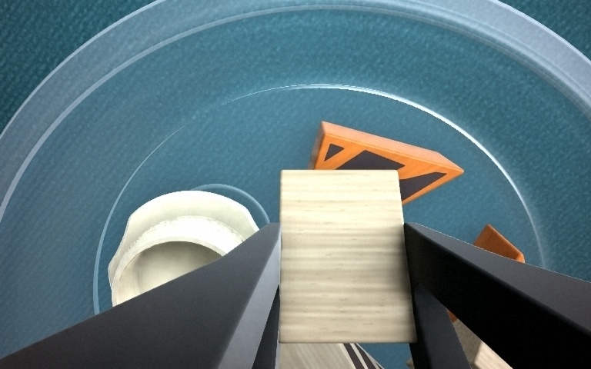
Query: The plain wood triangle block at x=351, y=214 — depth?
Result: 106mm
Query: I need to know: is the spot at x=305, y=308 over 40mm from the camera? Return a boolean.
Result: True
Query: Looking at this photo, is the spot at x=283, y=193 farther from the camera than the spot at x=492, y=277? Return a boolean.
Result: True
Query: What is the true 3D distance from the spot at x=346, y=251 to the plain wood triangle block at x=351, y=214?
Result: 9mm
Query: What's the camera's distance to the spot at x=381, y=199?
Result: 108mm
Query: Which lies at a shorter distance from the camera: the spot at x=320, y=181 or the spot at x=445, y=252?
Result: The spot at x=445, y=252
